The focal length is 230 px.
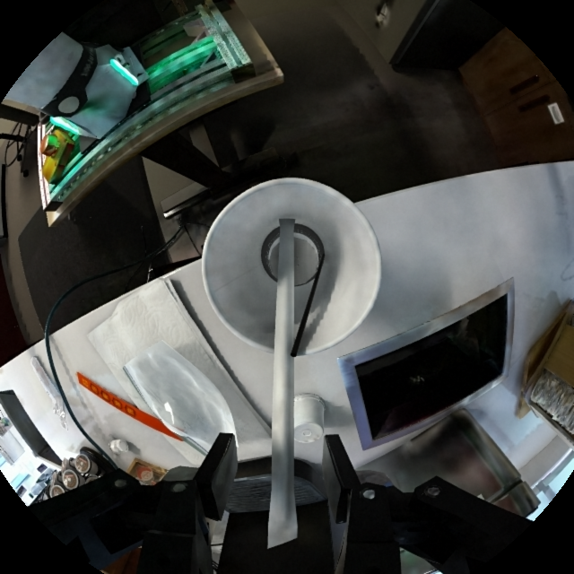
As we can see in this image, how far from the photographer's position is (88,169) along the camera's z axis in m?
0.30

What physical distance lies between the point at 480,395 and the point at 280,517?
1.278 feet

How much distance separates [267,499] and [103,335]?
356 mm

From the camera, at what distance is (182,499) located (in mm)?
41

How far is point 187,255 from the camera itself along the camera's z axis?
110.5cm

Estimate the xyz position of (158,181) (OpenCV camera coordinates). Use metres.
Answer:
(-0.681, -0.557, 1.025)

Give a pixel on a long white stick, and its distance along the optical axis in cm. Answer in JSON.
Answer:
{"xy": [282, 484], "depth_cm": 7.7}

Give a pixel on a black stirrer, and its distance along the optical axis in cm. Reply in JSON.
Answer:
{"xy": [313, 290], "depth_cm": 16.0}

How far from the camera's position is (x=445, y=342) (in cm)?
44.1

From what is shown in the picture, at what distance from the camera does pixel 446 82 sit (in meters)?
0.83

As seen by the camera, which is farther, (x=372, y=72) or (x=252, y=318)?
(x=372, y=72)

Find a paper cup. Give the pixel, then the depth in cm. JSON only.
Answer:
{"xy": [324, 210], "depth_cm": 13.2}

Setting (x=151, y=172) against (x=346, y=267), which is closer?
(x=346, y=267)

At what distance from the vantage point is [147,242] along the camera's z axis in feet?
3.54

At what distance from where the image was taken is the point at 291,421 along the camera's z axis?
9.6cm

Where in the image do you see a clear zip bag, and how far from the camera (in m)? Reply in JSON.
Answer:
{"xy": [160, 374], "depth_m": 0.246}

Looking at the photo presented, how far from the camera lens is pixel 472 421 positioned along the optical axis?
0.770ft

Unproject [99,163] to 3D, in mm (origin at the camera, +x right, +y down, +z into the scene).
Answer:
(-363, -238, 305)

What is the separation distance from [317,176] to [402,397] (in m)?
0.97

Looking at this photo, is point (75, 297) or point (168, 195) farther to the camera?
point (75, 297)

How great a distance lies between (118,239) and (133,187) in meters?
0.30
